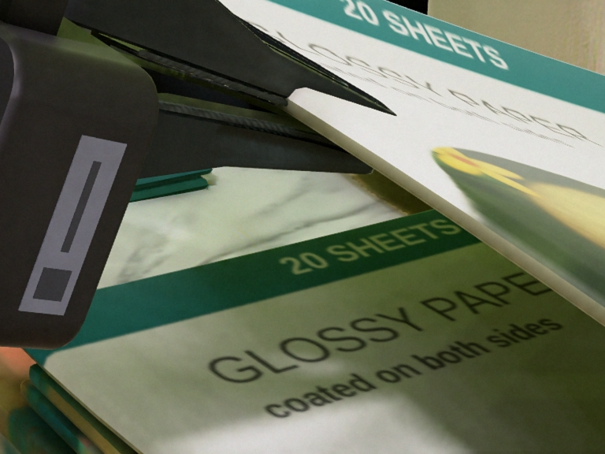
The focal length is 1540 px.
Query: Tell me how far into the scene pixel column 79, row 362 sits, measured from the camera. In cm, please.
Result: 35.6cm
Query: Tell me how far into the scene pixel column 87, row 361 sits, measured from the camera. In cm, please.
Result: 35.7cm
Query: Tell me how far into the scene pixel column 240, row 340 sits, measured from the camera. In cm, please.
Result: 37.4cm
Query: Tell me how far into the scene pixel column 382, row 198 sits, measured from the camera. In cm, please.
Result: 65.8cm
